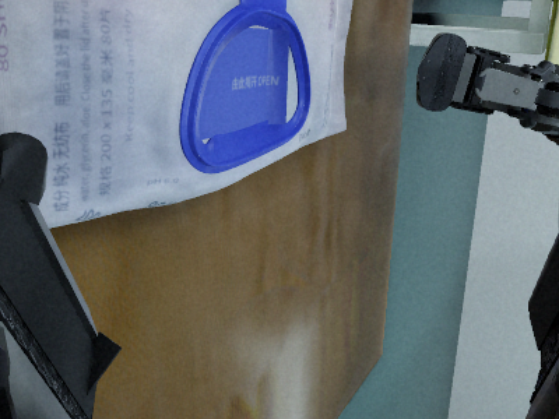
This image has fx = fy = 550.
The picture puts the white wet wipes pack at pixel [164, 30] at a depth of 21 cm.
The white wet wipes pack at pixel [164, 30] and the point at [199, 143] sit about 5 cm from each other.
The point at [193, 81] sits 22 cm from the camera.
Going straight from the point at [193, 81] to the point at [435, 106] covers 26 cm.
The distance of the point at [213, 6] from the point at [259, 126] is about 7 cm.
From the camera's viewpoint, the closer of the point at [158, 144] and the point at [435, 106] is the point at [158, 144].
